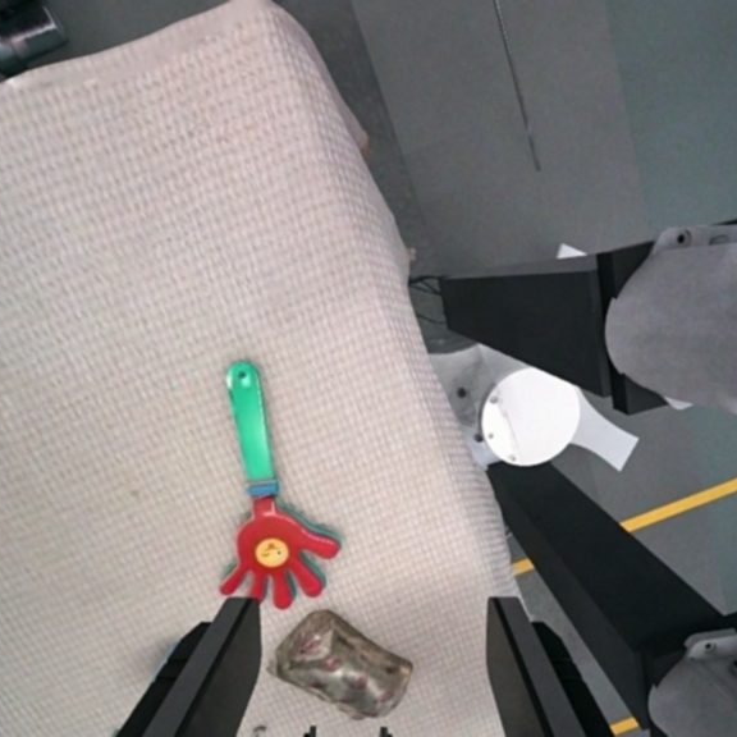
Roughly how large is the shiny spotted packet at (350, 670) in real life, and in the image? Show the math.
Actual size ≈ 14.8 cm
Opposite edges: (287, 635), (401, 699)
Size in pixels = √((401 − 287)² + (699 − 635)²) = 131 px
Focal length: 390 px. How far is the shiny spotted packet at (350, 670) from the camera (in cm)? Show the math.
Distance from the camera = focal length × actual size ÷ size in pixels = 390 × 14.8 ÷ 131 = 44.1 cm
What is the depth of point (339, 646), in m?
0.430
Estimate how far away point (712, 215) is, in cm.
111.3
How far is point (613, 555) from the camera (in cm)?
66.8
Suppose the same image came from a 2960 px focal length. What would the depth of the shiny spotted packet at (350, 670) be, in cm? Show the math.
Distance from the camera = focal length × actual size ÷ size in pixels = 2960 × 14.8 ÷ 131 = 334.4 cm
